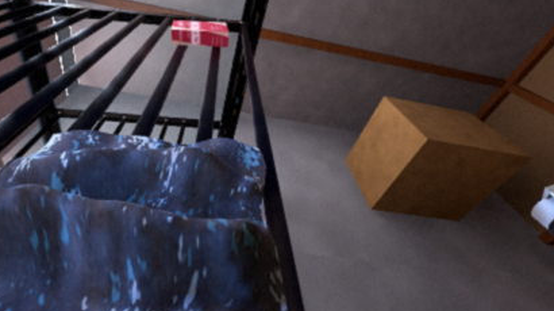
How far is the point at (47, 58) from me, looking through this camera? In millimetres, please. Answer: around 252 mm
How far is the red box at (183, 37) from me, looking through this camera? In millimetres, please. Answer: around 336 mm
How far is the point at (206, 96) from me, looking through this camera? In millimetres, please. Answer: around 245 mm
How far is the point at (108, 20) from me, looking through this camera? In millimetres, please. Answer: around 392 mm
How far is the point at (229, 225) from me, looking through this camera? In millimetres, please. Answer: around 107 mm
How far is the point at (191, 308) from me, looking through this camera? In millimetres, please. Answer: around 100 mm
